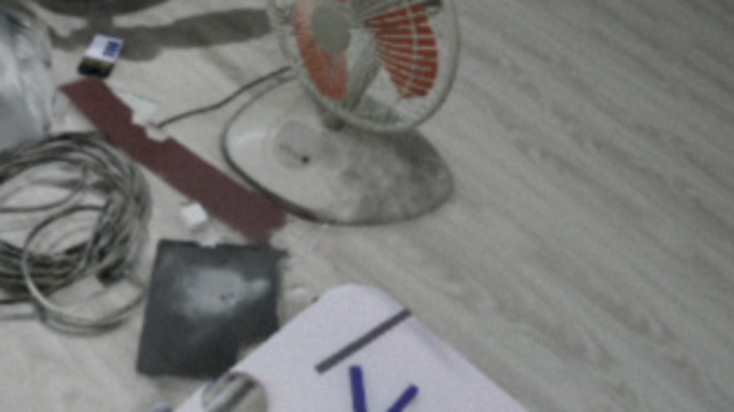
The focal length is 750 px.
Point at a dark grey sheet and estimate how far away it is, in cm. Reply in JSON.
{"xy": [188, 319], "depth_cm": 120.7}
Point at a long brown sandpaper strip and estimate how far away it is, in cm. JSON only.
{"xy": [136, 141], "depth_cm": 149.7}
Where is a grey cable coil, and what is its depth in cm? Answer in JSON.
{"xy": [38, 263], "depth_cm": 122.1}
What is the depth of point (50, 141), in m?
1.428
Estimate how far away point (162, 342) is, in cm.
116.9
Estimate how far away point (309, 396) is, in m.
0.861
